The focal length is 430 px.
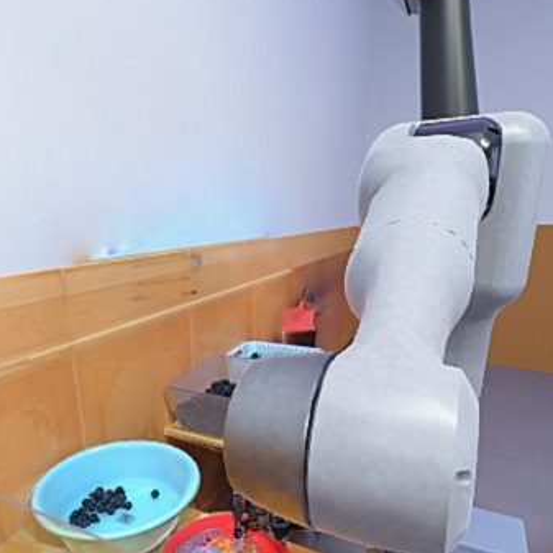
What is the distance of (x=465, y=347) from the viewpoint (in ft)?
1.934

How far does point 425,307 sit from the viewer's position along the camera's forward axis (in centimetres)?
23.5

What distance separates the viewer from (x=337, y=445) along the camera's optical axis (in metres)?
0.172

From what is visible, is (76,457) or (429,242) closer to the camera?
(429,242)

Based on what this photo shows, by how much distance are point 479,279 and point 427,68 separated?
1.012 ft

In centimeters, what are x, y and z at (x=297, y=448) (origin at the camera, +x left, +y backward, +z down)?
(-0.9, -17.8, 7.6)

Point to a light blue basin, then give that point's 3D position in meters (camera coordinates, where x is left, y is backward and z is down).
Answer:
[74, 483], at (0.419, -0.788, 0.431)

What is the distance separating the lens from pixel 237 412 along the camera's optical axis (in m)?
0.199

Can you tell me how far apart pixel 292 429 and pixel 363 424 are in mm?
31

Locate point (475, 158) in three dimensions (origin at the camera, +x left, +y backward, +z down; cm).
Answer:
(-16.4, -40.2, -9.3)

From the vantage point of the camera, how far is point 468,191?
14.83 inches

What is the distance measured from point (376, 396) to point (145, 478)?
2.799 feet

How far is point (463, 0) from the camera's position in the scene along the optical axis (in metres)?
0.647

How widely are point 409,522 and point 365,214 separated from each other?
0.314 meters

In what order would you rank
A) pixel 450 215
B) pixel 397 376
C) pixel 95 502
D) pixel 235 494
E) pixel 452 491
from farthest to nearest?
pixel 95 502 > pixel 235 494 > pixel 450 215 > pixel 397 376 > pixel 452 491

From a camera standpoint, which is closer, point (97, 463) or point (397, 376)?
point (397, 376)

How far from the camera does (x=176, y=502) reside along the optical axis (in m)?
0.796

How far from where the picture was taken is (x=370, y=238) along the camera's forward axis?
0.318m
